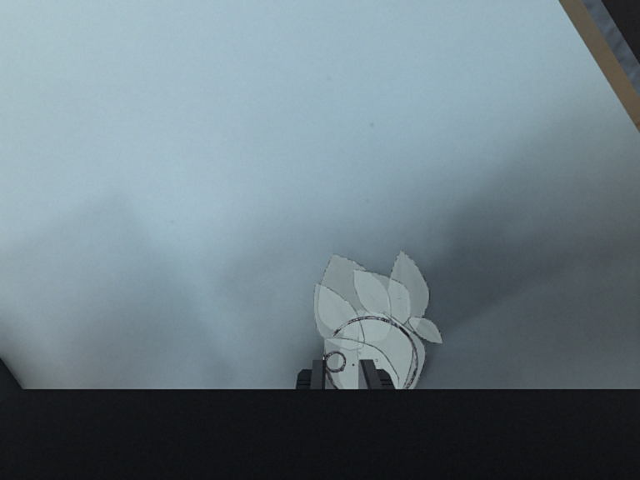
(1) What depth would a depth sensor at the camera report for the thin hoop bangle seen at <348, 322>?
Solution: 21.1 cm
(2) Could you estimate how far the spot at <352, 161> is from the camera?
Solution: 20.1 cm
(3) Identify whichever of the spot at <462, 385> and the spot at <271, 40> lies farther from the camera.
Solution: the spot at <462, 385>
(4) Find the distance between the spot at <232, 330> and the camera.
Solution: 21.7 cm
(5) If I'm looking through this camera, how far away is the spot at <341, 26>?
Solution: 19.0 cm
